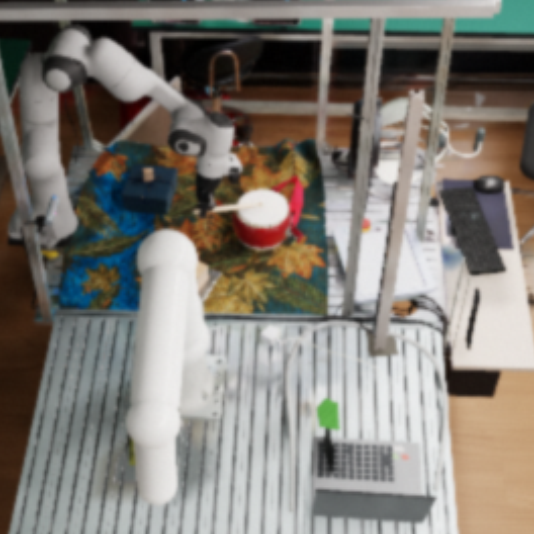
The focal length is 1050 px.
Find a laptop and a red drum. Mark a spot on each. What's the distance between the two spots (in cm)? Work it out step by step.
Laptop: at (346, 480), depth ~ 260.8 cm
Red drum: at (270, 231), depth ~ 317.1 cm
Offset across the image ~ 68.7 cm
Depth offset = 317.1 - 260.8 = 56.3 cm
Straight-line distance = sqrt(offset across the image**2 + depth offset**2) = sqrt(68.7**2 + 56.3**2) = 88.8 cm
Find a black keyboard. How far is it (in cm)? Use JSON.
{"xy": [470, 243], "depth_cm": 316.9}
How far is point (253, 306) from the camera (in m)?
3.10
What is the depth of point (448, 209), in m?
3.27
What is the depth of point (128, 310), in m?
3.14
